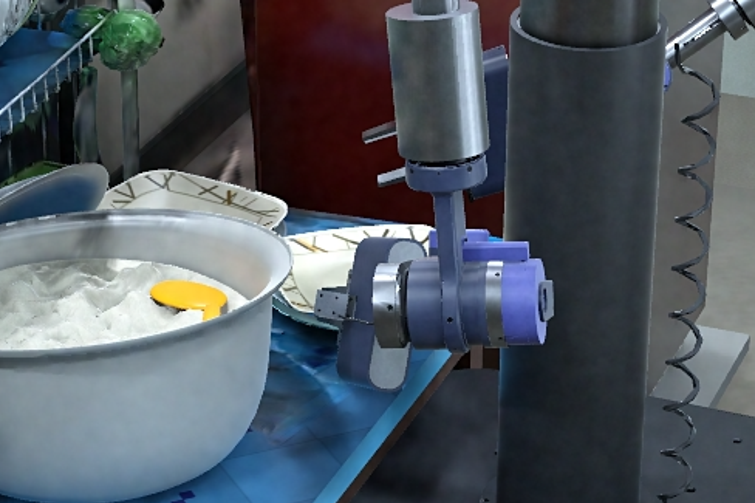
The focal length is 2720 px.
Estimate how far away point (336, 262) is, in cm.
321.2
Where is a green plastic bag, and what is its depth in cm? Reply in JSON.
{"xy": [124, 34], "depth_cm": 328.9}
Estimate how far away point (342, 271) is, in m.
3.194
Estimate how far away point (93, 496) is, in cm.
273.2
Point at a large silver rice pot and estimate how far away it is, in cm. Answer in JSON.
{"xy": [105, 420], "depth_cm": 267.1}
